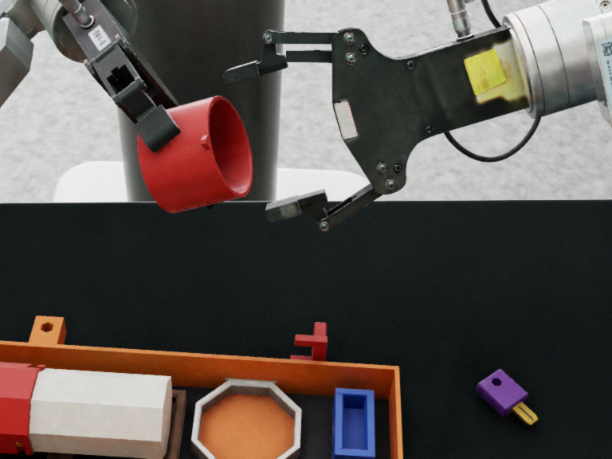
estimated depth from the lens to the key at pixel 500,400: 648 millimetres
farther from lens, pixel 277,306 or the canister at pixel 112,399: pixel 277,306
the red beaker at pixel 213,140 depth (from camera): 570 millimetres
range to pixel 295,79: 2113 millimetres
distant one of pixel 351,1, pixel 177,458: pixel 351,1
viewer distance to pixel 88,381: 584 millimetres
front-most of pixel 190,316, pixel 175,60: pixel 190,316
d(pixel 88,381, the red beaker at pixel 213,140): 158 millimetres
